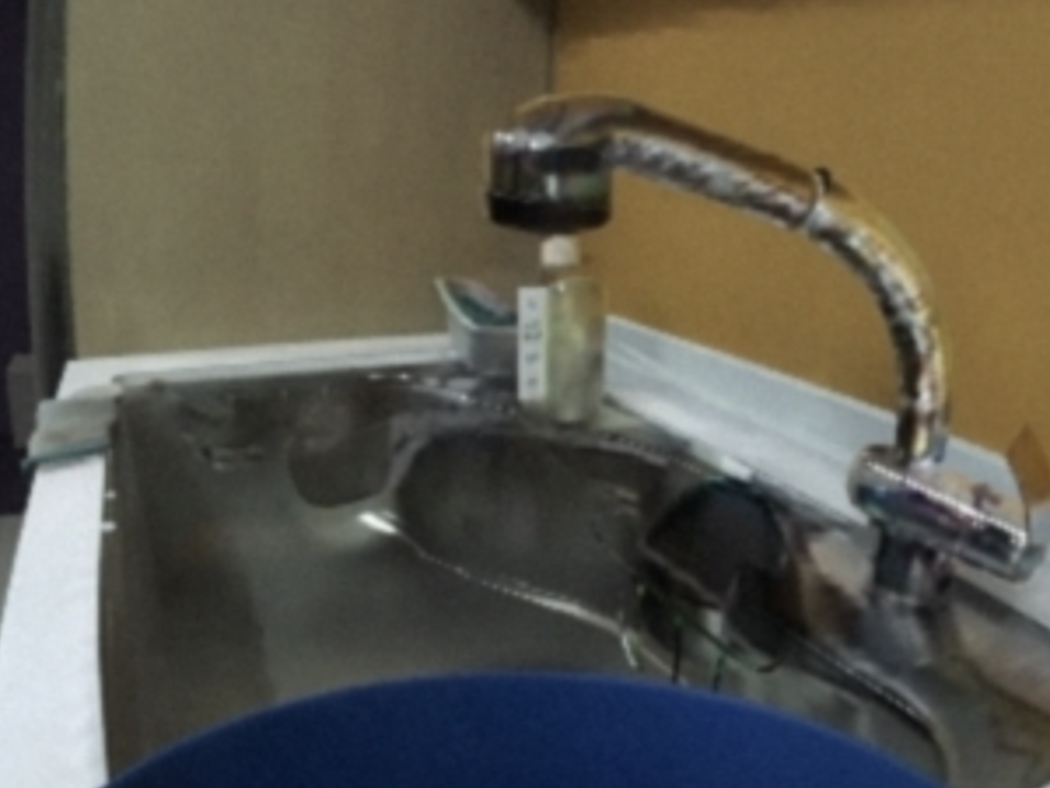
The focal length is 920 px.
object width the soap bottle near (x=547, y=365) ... 8.1 cm
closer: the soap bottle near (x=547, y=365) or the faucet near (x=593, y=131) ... the faucet
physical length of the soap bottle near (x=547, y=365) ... 12.7 cm
